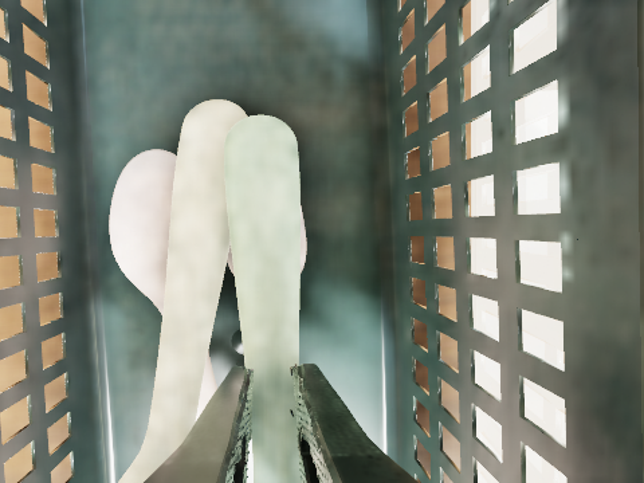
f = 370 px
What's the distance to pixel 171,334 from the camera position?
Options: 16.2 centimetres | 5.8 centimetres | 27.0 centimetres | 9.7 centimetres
9.7 centimetres
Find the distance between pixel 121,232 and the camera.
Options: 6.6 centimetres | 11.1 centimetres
11.1 centimetres
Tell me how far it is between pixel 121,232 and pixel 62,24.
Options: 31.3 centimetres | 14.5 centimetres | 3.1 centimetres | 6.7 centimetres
6.7 centimetres
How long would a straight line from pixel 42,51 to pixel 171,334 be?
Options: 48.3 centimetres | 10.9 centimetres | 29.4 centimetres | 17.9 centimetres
10.9 centimetres
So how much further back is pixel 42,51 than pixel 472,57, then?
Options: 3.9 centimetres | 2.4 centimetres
3.9 centimetres
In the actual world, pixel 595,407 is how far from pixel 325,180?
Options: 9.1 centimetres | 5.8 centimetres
9.1 centimetres
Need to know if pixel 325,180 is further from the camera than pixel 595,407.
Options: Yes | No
Yes
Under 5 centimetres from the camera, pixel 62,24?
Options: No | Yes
No
